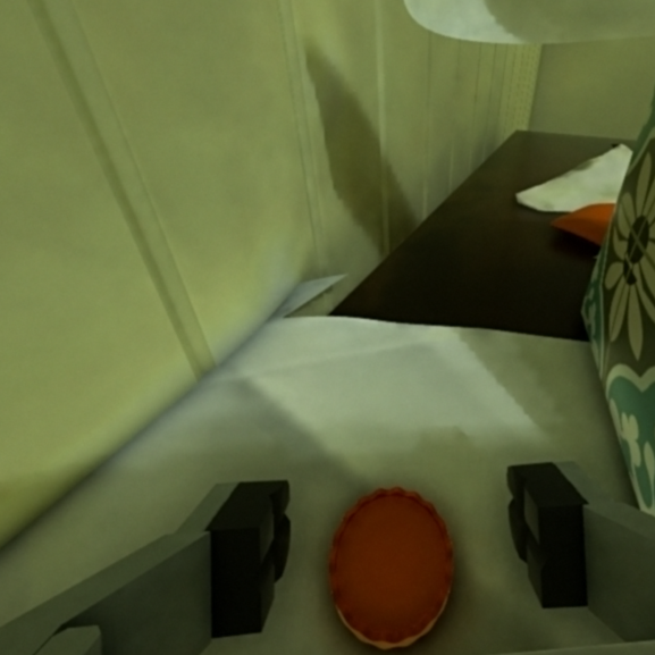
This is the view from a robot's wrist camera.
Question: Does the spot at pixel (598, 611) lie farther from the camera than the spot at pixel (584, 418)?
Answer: no

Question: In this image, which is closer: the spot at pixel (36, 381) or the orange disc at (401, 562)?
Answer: the orange disc at (401, 562)

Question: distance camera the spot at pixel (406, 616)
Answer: 9.4 cm

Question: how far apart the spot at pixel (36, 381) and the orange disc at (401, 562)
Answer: 11.0 cm

